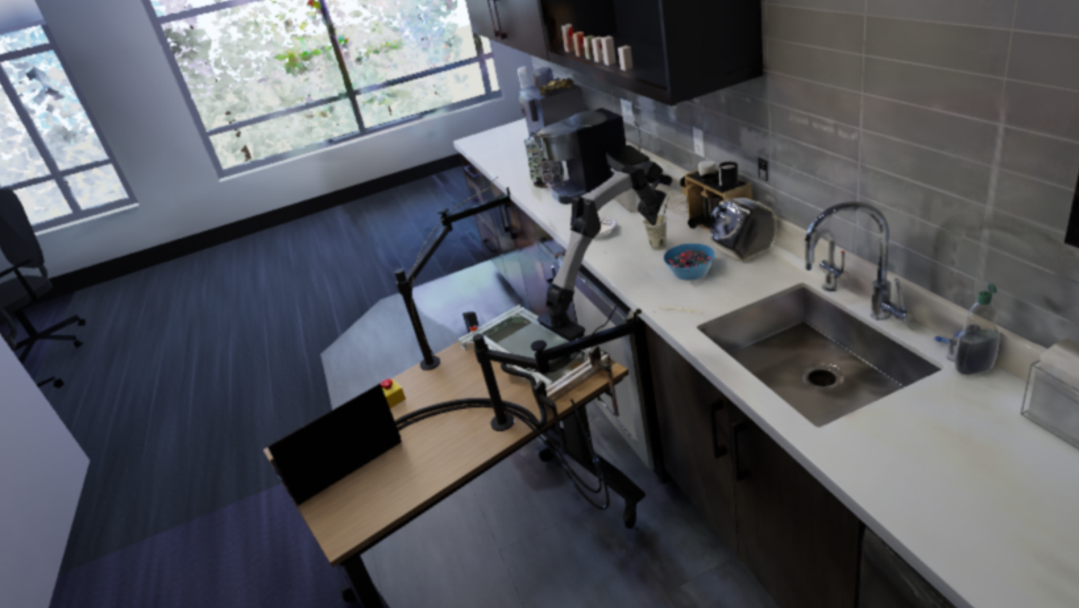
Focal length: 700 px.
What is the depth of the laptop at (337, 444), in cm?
191.4
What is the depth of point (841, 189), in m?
2.114
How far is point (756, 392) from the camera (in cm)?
186.8
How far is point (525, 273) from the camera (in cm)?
375.7
